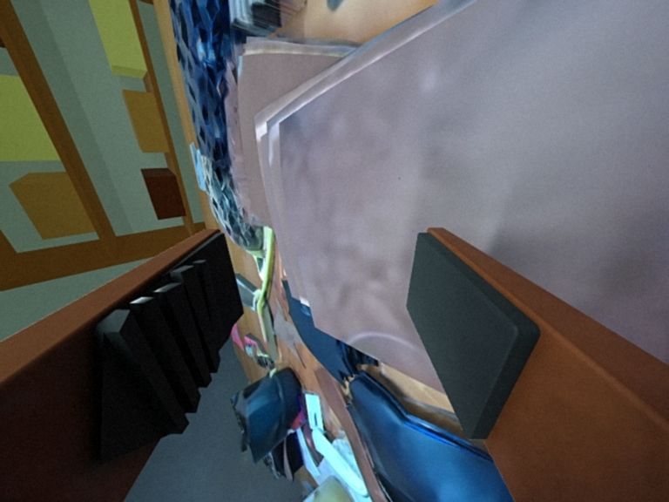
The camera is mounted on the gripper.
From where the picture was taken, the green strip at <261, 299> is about 0.49 m away.
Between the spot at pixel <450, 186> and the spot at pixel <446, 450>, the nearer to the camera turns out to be the spot at pixel <450, 186>.
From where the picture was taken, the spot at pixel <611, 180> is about 0.05 m away.
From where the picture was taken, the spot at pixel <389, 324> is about 0.13 m away.
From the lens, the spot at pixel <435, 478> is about 0.18 m away.
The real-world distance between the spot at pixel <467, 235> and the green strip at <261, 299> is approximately 0.47 m.
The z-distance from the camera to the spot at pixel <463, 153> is 0.08 m.
